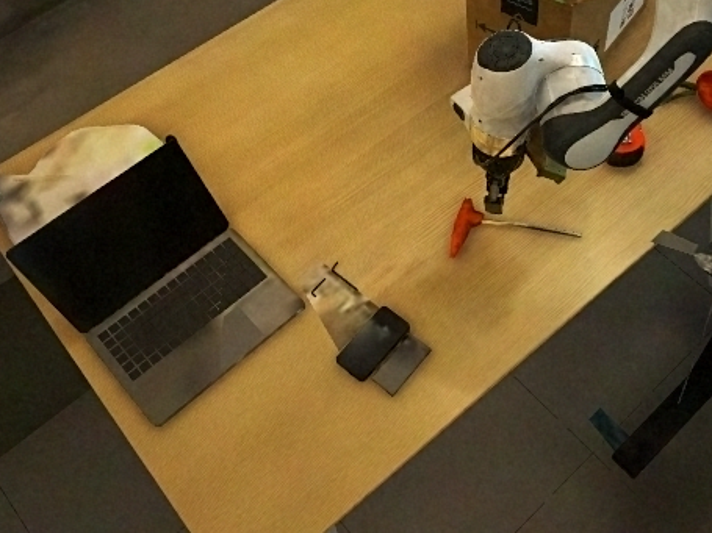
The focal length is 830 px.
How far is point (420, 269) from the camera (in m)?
1.36
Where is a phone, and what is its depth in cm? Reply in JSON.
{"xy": [366, 341], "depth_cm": 128.7}
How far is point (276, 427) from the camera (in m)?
1.23
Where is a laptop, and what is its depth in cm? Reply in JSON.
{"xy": [93, 282], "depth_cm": 127.1}
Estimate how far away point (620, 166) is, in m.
1.45
